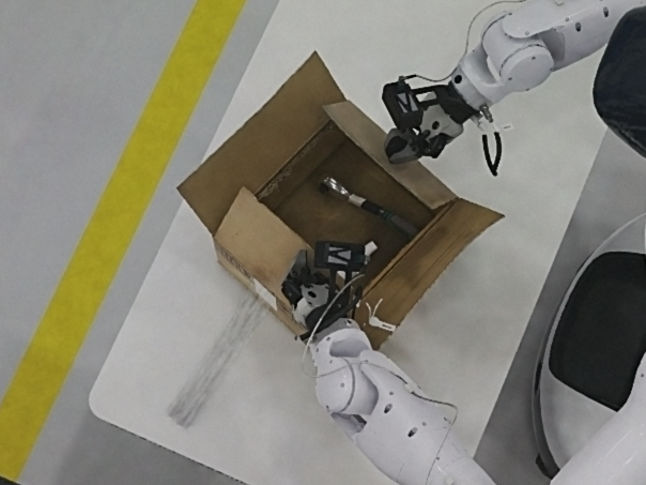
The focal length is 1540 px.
Less than 5 m from the camera: is that where the spot at pixel (x=300, y=99) is? Reply YES or NO. YES
please estimate depth for the spot at pixel (x=131, y=375)
Answer in a sentence. Relative to the camera, the spot at pixel (x=131, y=375) sits at a depth of 2.45 m.
Determine whether the ratchet wrench at (x=325, y=180) is located at a distance greater than 3 m from the camera. Reply YES or NO. NO
Range to the spot at pixel (x=548, y=446)? Answer in a sentence. The distance between the lens and the spot at pixel (x=548, y=446) is 2.80 m.
